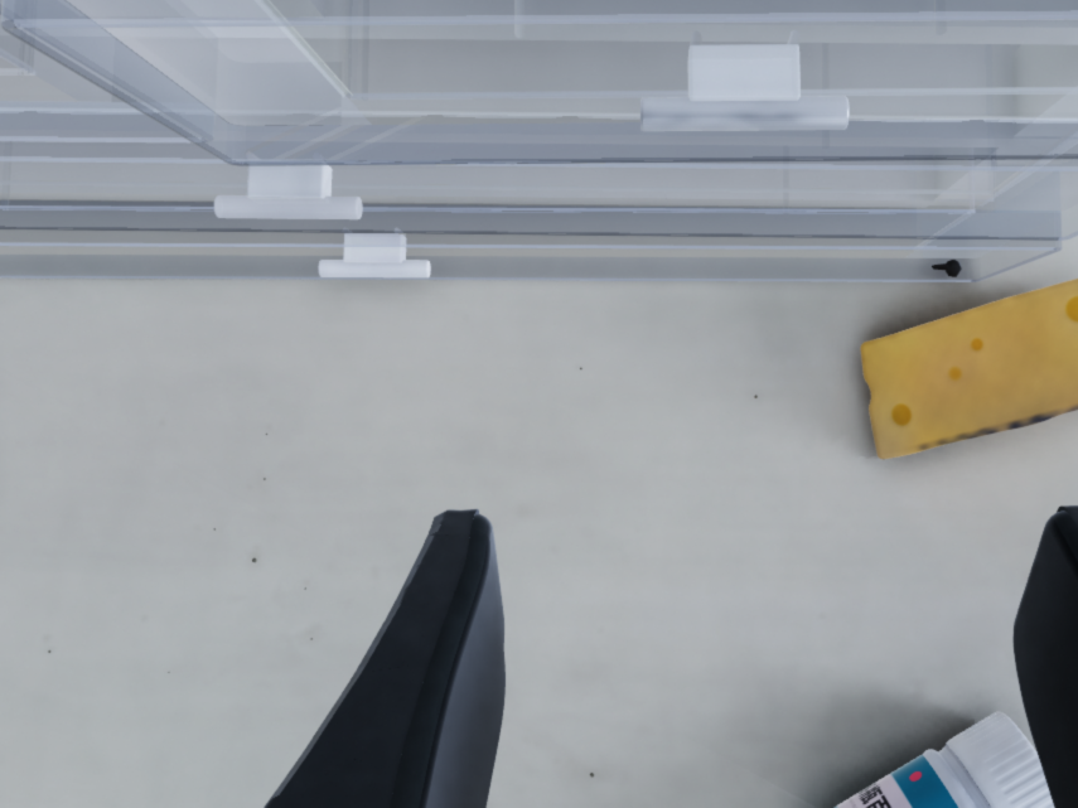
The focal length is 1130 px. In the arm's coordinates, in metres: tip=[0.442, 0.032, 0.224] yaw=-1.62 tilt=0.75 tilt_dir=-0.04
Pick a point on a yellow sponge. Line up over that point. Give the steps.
Yellow sponge: pixel (950, 358)
Spot straight below the gripper: (691, 476)
Error right in the picture ≈ 0.070 m
Error up in the picture ≈ 0.034 m
Picture right, in the arm's axes = (cos(yaw), sin(yaw)) = (cos(-1.62), sin(-1.62)) = (-0.049, -0.999)
Picture up, in the arm's axes = (-sin(yaw), cos(yaw)) = (0.999, -0.049)
Move = error right × picture right + error up × picture up = 0.070 × (-0.049, -0.999) + 0.034 × (0.999, -0.049) = (0.031, -0.072) m
New position = tip + move = (0.442, 0.032) + (0.031, -0.072) = (0.473, -0.040) m
Distance to move = √(0.031² + (-0.072)²) = 0.078 m
Lined up before moving (within 0.02 m)? 0.078 ≥ 0.02, so no
